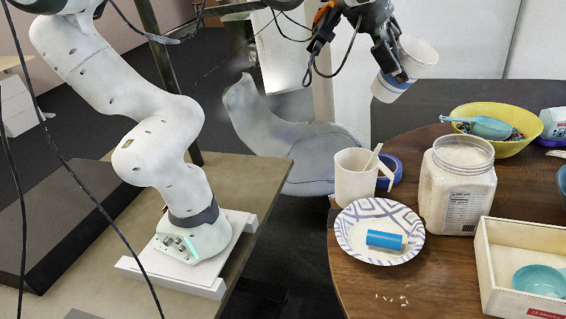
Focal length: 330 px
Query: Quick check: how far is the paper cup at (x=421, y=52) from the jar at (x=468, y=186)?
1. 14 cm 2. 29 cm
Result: 2
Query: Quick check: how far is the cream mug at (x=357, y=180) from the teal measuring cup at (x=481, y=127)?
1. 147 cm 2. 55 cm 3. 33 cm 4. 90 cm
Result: 3
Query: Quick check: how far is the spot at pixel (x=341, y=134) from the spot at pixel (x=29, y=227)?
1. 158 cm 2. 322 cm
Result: 1
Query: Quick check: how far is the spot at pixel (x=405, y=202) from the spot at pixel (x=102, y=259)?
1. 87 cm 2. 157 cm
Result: 1
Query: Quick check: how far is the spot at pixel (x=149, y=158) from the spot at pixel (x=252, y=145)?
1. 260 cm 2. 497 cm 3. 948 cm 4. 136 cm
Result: 4
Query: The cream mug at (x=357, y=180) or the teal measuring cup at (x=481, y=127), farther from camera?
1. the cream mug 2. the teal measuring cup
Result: 2
